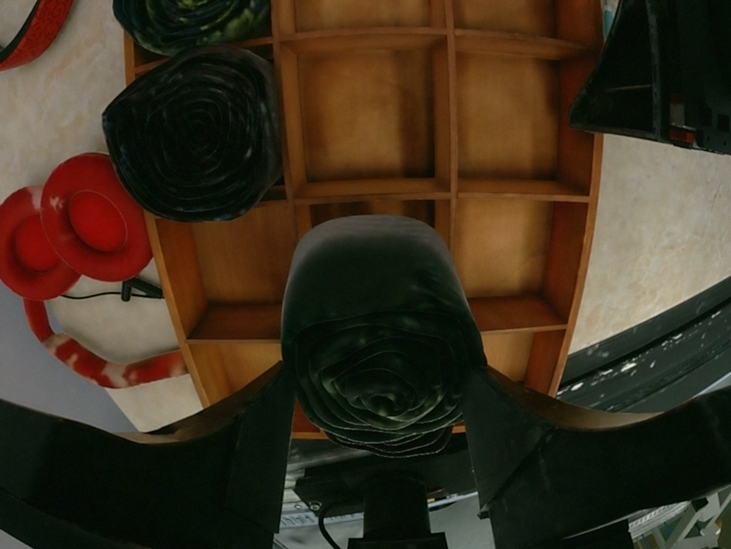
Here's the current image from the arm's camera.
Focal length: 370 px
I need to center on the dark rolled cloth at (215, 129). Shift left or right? left
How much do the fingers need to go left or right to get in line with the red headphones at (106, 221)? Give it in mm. 170 millimeters to the left
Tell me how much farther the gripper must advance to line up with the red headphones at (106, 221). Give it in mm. approx. 90 millimeters
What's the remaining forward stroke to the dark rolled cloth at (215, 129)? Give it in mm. approx. 80 millimeters
